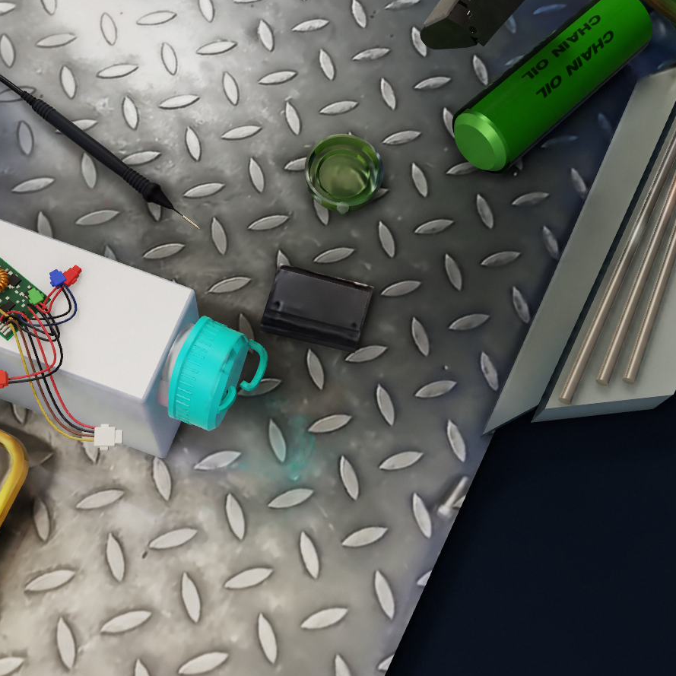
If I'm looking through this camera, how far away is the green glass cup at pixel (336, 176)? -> around 23.3 in
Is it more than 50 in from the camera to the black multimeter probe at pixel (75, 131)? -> no
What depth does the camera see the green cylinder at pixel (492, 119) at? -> around 22.2 in
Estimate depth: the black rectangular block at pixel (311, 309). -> around 21.6 in
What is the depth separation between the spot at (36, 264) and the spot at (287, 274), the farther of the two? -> around 4.1 in
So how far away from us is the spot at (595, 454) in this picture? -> around 22.5 in
